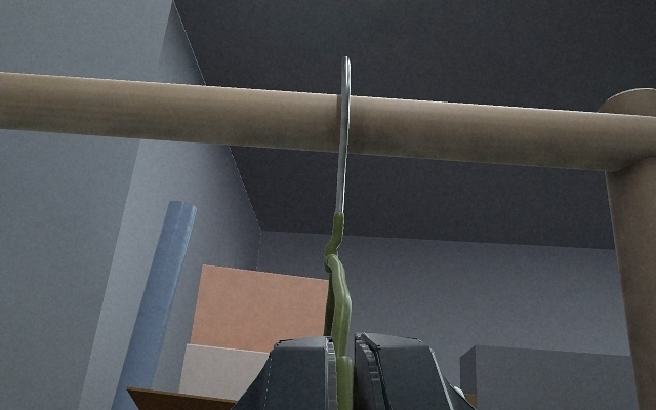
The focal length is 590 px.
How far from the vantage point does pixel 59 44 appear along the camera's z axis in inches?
35.10

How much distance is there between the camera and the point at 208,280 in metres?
1.756

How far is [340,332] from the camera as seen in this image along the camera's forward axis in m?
0.139

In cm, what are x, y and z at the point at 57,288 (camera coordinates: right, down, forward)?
(-37.0, 11.5, 81.0)

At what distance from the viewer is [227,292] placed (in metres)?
1.753

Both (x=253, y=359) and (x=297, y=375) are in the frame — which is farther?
(x=253, y=359)

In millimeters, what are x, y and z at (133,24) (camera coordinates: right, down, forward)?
(-328, -306, 998)

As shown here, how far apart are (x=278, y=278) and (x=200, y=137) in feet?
5.171

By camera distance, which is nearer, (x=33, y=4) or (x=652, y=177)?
(x=652, y=177)

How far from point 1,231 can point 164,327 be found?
379mm

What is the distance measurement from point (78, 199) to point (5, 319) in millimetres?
193

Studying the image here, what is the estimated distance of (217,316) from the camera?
1.721 meters

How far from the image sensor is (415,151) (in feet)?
0.803

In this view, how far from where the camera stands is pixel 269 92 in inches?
9.69

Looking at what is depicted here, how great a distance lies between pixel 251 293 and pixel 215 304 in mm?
110

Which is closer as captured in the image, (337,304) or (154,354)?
(337,304)

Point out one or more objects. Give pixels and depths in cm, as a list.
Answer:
- olive hanger (337, 320): 14.1 cm

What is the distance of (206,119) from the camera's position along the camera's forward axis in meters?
0.242
